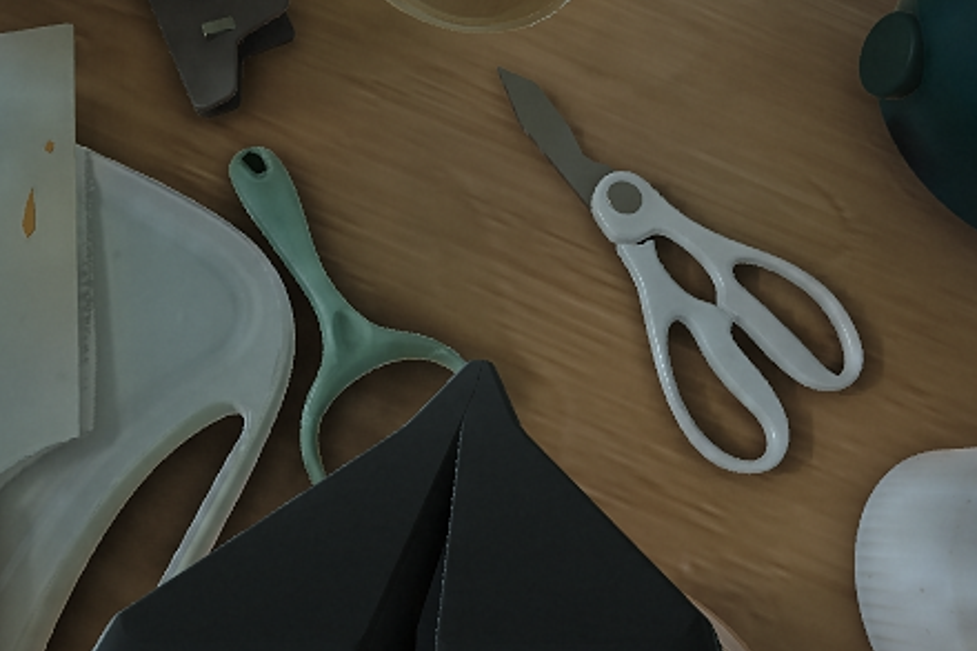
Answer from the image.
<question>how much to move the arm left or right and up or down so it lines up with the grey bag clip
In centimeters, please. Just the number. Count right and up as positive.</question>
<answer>(-12.4, 4.2)</answer>
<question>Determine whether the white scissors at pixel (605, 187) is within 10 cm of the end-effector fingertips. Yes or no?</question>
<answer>No.</answer>
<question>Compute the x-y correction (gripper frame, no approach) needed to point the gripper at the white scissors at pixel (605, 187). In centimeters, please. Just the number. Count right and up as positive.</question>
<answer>(3.9, -2.3)</answer>
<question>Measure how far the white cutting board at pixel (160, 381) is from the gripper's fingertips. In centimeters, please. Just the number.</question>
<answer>13.4</answer>
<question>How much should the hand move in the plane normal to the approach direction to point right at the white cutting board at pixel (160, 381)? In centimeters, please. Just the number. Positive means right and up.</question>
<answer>(-10.3, -5.1)</answer>
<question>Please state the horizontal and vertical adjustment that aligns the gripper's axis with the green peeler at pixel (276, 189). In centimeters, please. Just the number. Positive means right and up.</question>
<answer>(-8.2, -1.3)</answer>
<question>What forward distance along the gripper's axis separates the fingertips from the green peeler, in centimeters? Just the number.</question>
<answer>13.0</answer>
